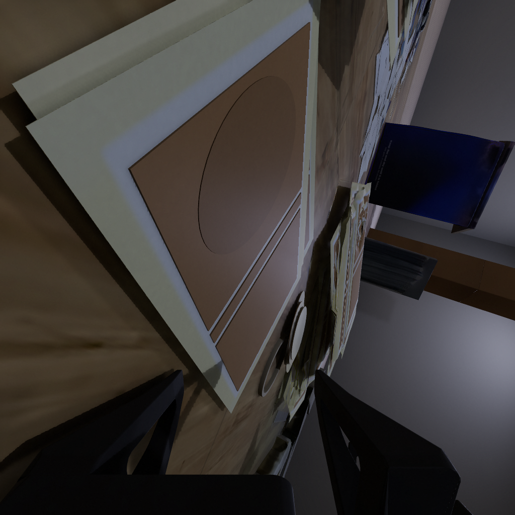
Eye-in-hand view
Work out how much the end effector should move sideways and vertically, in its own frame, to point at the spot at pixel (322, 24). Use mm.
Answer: Right: 45mm / up: 193mm
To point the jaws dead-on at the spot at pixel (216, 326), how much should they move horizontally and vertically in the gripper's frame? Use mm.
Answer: Left: 18mm / up: 23mm
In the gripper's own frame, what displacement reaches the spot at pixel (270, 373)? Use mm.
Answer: Right: 24mm / down: 182mm / forward: 226mm
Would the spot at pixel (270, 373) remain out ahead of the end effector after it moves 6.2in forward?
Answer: Yes
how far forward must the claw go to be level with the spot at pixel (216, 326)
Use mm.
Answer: 16mm
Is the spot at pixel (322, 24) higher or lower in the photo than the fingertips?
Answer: Higher
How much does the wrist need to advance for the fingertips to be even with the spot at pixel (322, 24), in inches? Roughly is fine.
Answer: 4in
